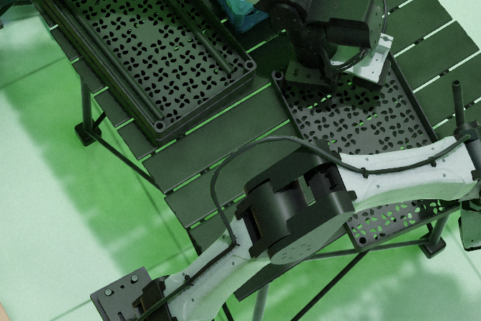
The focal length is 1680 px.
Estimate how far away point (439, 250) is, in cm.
277.2
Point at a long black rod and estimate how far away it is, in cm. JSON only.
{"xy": [457, 105], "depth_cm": 213.1}
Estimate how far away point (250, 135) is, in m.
2.311
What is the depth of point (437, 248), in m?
2.771
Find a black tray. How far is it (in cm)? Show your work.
Location: (371, 145)
Edge pixels: (287, 116), (415, 96)
Size in the image = sqrt((415 - 287)**2 + (116 - 96)**2) = 130 px
Actual size ~ 18.3 cm
Distance from the camera = focal length * actual size / size in the image = 1680 * 18.3 / 130 = 236.5 cm
